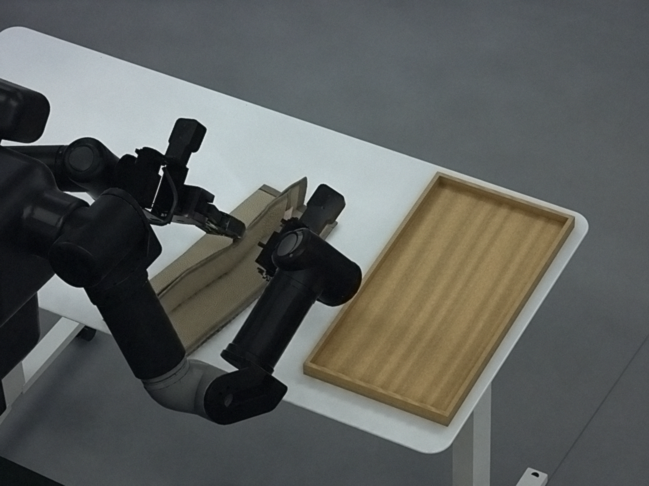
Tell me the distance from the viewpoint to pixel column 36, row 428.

525 cm

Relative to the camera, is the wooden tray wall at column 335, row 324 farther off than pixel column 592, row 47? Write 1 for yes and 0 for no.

0

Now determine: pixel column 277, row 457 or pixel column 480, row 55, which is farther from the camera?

Pixel column 480, row 55

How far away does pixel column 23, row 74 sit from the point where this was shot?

481 cm

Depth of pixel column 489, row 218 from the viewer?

449 cm

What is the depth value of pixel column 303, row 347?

431 cm

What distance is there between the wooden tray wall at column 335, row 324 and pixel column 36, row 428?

114 cm

